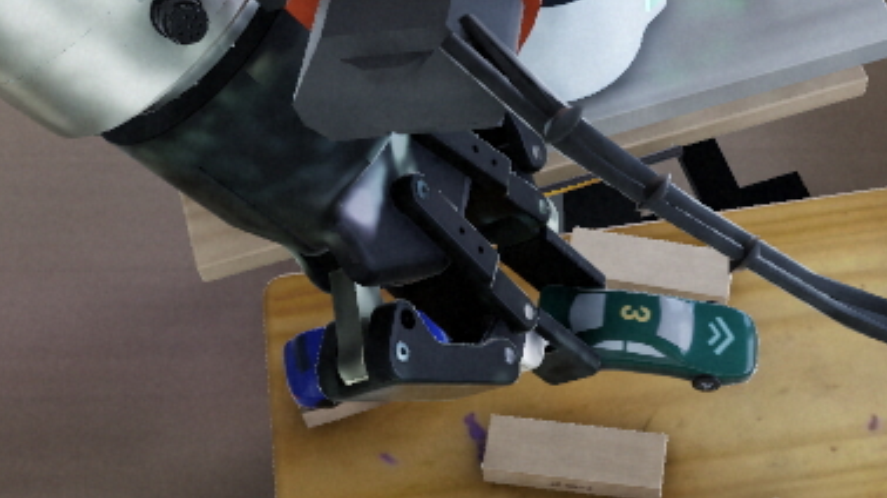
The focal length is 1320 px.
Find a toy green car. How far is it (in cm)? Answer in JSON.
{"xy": [672, 325], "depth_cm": 43.9}
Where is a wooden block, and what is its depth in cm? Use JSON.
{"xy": [632, 470], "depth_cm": 54.9}
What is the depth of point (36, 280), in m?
1.76
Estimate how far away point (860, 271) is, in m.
0.62
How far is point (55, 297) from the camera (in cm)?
174.4
